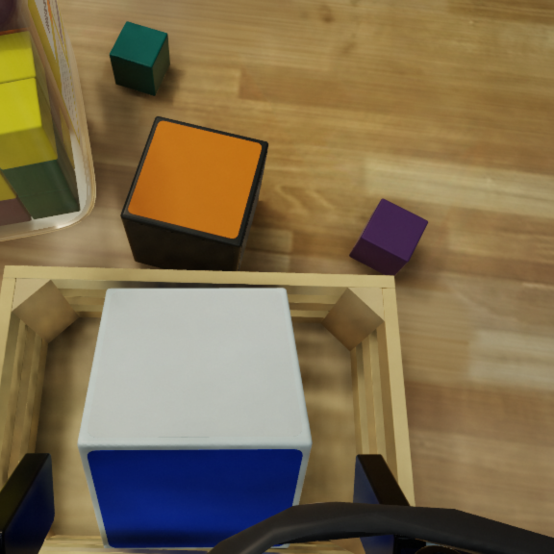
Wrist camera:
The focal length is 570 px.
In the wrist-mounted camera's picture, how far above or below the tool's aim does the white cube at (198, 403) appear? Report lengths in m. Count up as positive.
0.018
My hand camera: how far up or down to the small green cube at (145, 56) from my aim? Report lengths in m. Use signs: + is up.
0.152
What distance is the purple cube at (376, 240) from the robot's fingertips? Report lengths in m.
0.148
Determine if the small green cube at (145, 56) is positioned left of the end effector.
yes
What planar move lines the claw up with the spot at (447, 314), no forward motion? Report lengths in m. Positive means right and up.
(0.122, 0.019)
